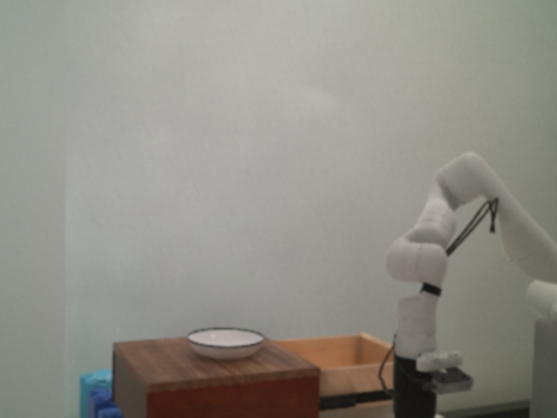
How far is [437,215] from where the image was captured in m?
1.315

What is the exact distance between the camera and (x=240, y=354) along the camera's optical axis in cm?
155.4

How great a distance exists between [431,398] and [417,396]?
0.027 metres

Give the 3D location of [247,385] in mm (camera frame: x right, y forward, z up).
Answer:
(-64, 1458, -362)

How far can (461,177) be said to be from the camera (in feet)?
4.710

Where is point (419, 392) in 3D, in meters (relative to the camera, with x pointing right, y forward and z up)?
(0.241, 1.223, -0.313)

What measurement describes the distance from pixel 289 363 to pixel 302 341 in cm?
29.7

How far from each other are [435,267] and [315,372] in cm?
44.6

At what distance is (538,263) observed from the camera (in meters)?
1.472

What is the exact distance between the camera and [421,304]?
121.8 centimetres

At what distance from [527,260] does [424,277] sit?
0.373 metres

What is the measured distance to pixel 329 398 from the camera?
156.9 cm

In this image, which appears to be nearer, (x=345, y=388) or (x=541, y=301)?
(x=345, y=388)

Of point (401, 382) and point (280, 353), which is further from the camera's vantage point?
point (280, 353)

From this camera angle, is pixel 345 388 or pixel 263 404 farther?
pixel 345 388

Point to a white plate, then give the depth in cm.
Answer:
(235,338), 169.6 cm

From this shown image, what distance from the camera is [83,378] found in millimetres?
2017

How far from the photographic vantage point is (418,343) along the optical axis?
1223 millimetres
